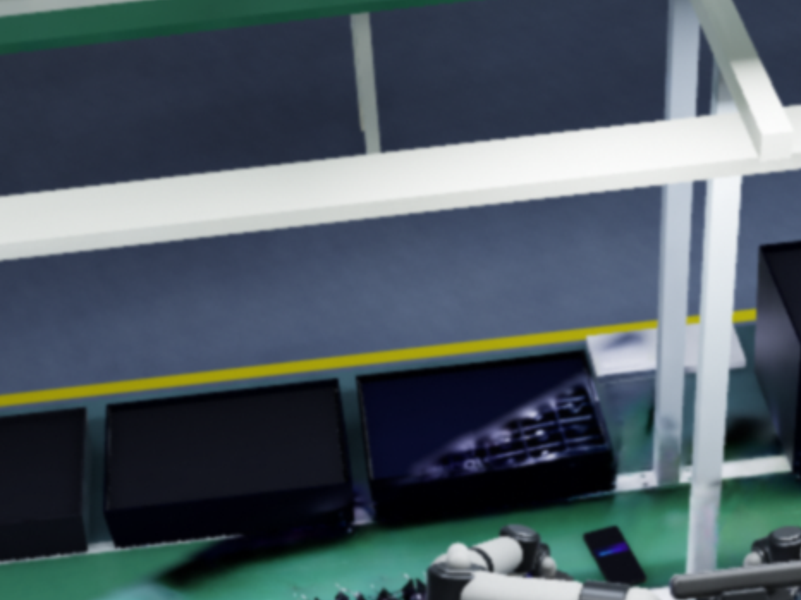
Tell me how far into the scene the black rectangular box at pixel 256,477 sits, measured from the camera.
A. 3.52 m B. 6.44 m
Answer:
A. 3.52 m
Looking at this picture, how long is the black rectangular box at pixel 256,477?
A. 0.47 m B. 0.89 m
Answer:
A. 0.47 m
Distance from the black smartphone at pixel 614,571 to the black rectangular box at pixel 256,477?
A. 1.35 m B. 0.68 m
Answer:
B. 0.68 m
